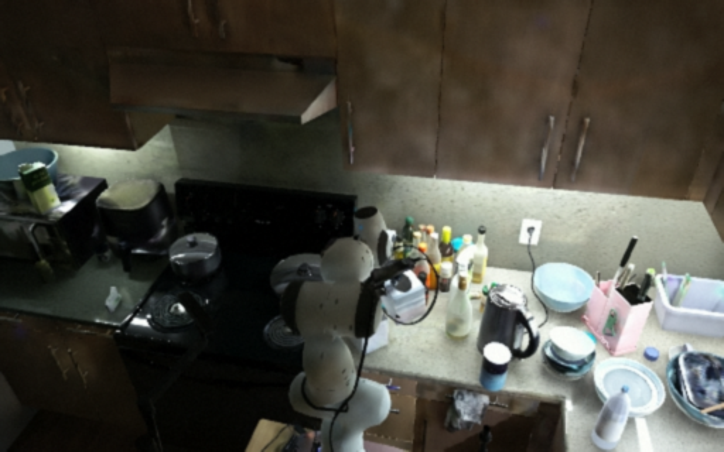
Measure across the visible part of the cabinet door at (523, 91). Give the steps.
Physical size: about 35.3 cm
Edge pixels: (441, 86), (571, 94)
Apparent size = sqrt((571 - 441)^2 + (94 - 86)^2) = 130 px
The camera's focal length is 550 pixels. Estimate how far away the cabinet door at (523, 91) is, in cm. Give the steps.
Distance = focal length * physical size / apparent size = 550 * 35.3 / 130 = 149.3 cm
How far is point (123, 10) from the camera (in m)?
1.625
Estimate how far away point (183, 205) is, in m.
2.251
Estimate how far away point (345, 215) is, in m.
2.114
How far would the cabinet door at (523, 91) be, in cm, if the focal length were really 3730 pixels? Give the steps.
Distance = focal length * physical size / apparent size = 3730 * 35.3 / 130 = 1012.8 cm
